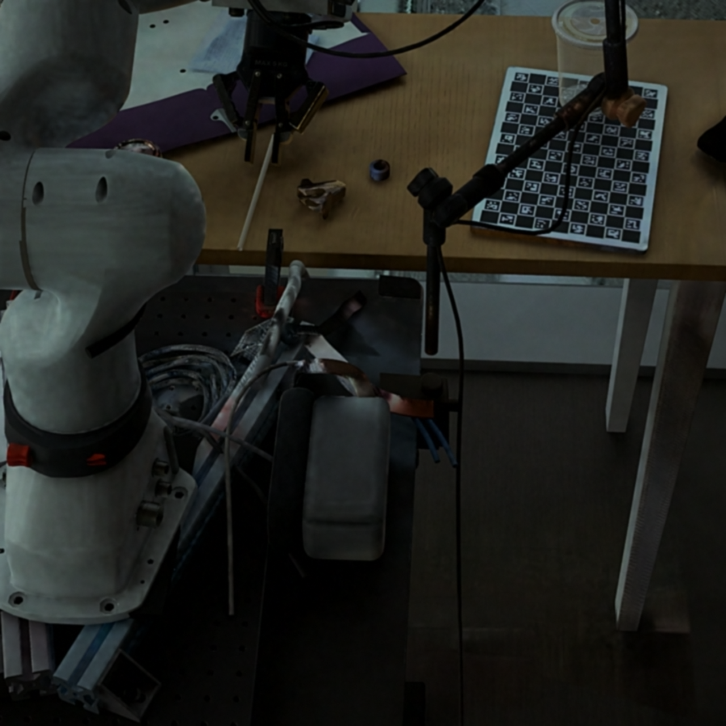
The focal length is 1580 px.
Operator: What distance is the plastic straw seen at <259, 186> from the camera at? No need to be exact. Don't use digits.
Robot: one hundred eighty-three centimetres
Operator: What distance is the grey rounded box seen at <353, 490> from the camera at? No need to be exact. Don't use digits.
Robot: one hundred forty-three centimetres
Operator: What distance is the grey cable seen at <170, 415> from the camera at? No need to be exact. Don't use digits.
Robot: one hundred fifty-four centimetres
Operator: What distance is the staple remover seen at <334, 194> from the camera at? No need to be exact. Don't use digits.
Robot: one hundred seventy-nine centimetres
Operator: What distance is the thick cable seen at <295, 273> from the camera at? No need to be exact. Don't use digits.
Robot: one hundred sixty-nine centimetres
Operator: What distance is the point at <715, 436> from the camera at? No need to be exact. Don't use digits.
Robot: two hundred fifty-two centimetres
Operator: Checking: how far is the point at <715, 436> from the grey rounded box seen at <353, 490>? No need to be exact. Don't use digits.
Robot: one hundred twenty-three centimetres
